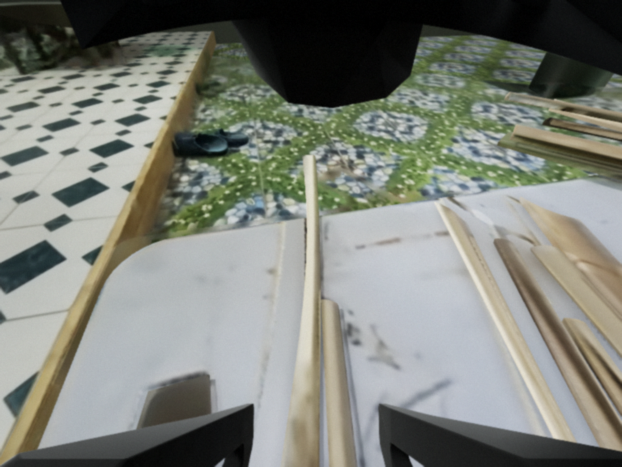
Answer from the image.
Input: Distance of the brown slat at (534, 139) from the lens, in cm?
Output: about 29.5 cm
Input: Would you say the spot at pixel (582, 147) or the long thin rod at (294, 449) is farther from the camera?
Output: the spot at pixel (582, 147)
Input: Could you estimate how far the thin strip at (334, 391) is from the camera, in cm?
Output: about 12.7 cm
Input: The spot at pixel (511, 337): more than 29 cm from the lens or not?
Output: nope
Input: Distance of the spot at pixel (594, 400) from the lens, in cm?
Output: about 12.4 cm
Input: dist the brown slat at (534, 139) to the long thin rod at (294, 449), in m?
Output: about 0.371 m
